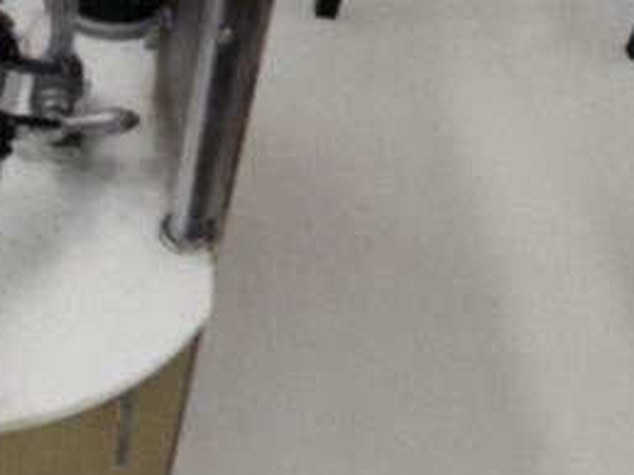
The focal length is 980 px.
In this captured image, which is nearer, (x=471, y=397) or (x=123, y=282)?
(x=123, y=282)

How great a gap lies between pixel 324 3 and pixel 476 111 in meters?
0.387

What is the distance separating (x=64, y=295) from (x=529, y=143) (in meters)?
1.328

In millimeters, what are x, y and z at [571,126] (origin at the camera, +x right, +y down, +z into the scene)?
(499, -221, 1946)

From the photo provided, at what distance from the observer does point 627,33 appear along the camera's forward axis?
2.235 metres

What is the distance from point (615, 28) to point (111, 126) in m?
1.747

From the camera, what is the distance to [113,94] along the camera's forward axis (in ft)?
2.847

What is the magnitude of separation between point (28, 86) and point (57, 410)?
1.079 feet

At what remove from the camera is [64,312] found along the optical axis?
0.700 m

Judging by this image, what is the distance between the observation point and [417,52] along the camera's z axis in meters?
2.011

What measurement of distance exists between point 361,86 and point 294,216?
0.396m

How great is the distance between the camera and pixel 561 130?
192.9cm

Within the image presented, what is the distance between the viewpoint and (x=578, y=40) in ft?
7.123

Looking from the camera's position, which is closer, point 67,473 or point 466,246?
point 67,473

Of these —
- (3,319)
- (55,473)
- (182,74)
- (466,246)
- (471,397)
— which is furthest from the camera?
(466,246)

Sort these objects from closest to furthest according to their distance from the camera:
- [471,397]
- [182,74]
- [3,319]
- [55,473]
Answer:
[3,319]
[182,74]
[55,473]
[471,397]

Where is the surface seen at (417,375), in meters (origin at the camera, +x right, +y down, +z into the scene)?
(0.142, 0.195, 1.454)

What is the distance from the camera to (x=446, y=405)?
1.431m

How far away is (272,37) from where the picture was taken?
6.373ft

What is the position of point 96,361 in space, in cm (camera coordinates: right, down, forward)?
(-15.1, 8.4, 67.9)

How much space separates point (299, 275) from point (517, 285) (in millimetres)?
359

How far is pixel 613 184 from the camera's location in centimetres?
184.7

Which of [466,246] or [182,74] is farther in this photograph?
[466,246]
